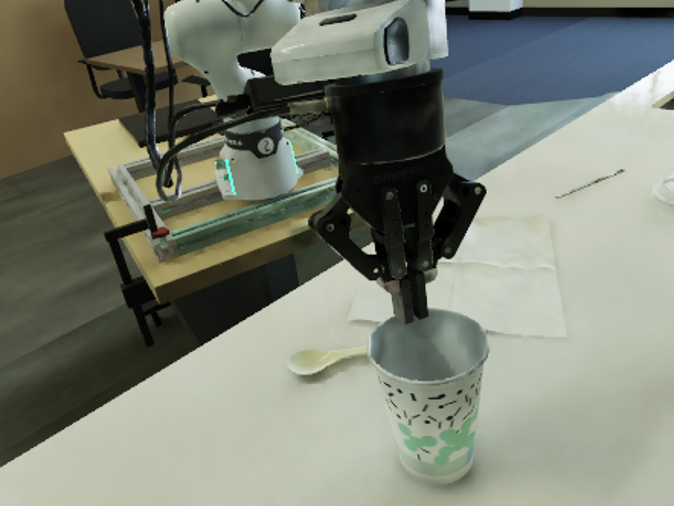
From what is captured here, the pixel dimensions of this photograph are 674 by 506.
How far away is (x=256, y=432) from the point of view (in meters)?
0.519

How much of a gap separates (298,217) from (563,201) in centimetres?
54.3

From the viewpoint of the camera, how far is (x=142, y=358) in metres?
2.001

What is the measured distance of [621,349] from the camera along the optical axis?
550 mm

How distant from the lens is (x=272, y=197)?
114.7cm

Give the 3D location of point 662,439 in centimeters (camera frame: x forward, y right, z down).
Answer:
(45.9, 26.4, 15.2)

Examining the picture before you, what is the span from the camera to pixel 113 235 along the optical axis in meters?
1.031

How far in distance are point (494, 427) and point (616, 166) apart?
23.17 inches

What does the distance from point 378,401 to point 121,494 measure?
0.239 meters

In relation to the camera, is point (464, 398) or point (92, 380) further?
point (92, 380)

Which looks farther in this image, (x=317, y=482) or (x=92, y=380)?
(x=92, y=380)

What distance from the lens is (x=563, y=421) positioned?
48.6cm

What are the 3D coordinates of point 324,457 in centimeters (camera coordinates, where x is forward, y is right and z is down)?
(48.5, -1.2, 17.7)

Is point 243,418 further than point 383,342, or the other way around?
point 243,418

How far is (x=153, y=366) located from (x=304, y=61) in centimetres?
185.1

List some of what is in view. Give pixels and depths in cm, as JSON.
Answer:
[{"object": "spoon", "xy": [302, 366], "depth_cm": 58.2}, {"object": "paper coffee cup", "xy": [426, 351], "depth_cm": 47.1}]

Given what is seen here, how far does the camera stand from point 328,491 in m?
0.456

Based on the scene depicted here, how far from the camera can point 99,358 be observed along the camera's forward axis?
6.666ft
